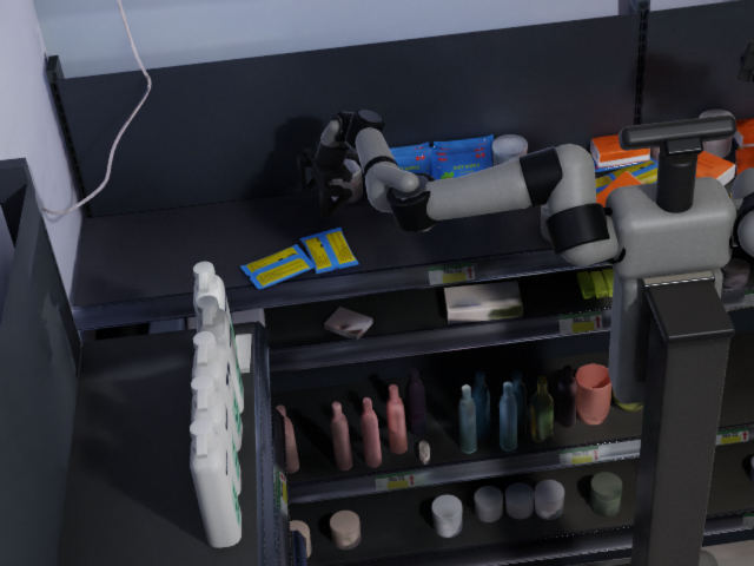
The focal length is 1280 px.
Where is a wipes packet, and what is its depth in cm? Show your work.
Position in the image: (273, 274)
Edge pixels: (249, 278), (307, 255)
Size in the image = √((307 - 249)² + (278 - 255)²) = 62 px
True size ≈ 12.7 cm
Depth = focal length × true size / size in the image = 1280 × 12.7 / 62 = 262.2 cm
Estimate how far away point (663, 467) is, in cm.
219.5
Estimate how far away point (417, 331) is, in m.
2.664
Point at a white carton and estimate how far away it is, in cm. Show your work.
Position in the image: (507, 295)
Edge pixels: (445, 306), (520, 298)
Size in the image = √((520 - 445)² + (306 - 298)²) = 75 px
True size ≈ 15.7 cm
Depth = focal length × true size / size in the image = 1280 × 15.7 / 75 = 267.9 cm
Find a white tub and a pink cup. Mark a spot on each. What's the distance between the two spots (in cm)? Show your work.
White tub: at (443, 507), depth ≈ 305.1 cm
Pink cup: at (586, 380), depth ≈ 297.8 cm
Gap across the image ≈ 44.9 cm
Depth gap = 305.1 - 297.8 = 7.3 cm
Distance = √(gap across the image² + depth gap²) = √(44.9² + 7.3²) = 45.5 cm
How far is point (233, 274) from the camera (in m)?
2.579
